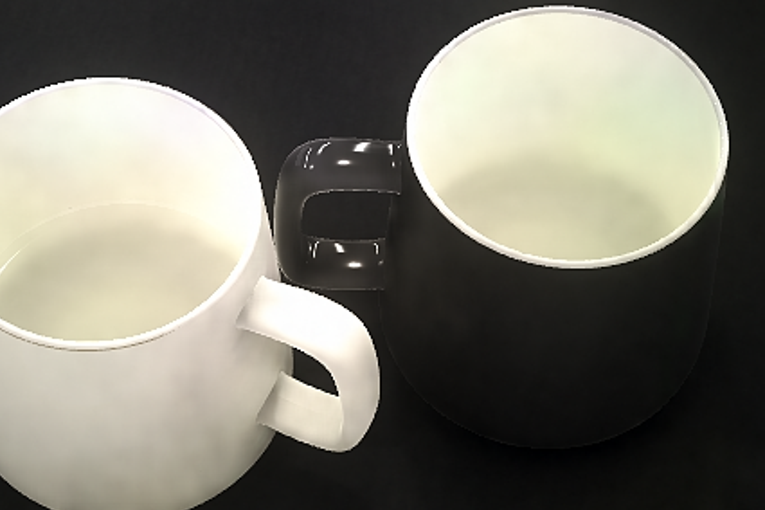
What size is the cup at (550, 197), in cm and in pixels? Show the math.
Real span ~ 11.6 cm
Edges: (399, 367), (682, 51)
Apparent span = sqrt((682 - 399)**2 + (367 - 51)**2) = 424 px
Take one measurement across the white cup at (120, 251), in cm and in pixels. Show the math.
Real span ~ 11.8 cm
Edges: (58, 84), (212, 497)
Apparent span = sqrt((212 - 58)**2 + (497 - 84)**2) = 441 px
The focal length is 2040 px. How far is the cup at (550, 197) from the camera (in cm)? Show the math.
Depth = focal length * real span / apparent span = 2040 * 11.6 / 424 = 55.8 cm
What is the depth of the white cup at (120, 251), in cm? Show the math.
Depth = focal length * real span / apparent span = 2040 * 11.8 / 441 = 54.6 cm
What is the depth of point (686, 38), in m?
0.649
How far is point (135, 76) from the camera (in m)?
0.645
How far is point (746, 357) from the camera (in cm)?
58.5
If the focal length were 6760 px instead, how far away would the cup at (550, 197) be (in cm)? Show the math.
Depth = focal length * real span / apparent span = 6760 * 11.6 / 424 = 184.9 cm
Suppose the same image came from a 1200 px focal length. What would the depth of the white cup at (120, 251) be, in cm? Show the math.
Depth = focal length * real span / apparent span = 1200 * 11.8 / 441 = 32.1 cm
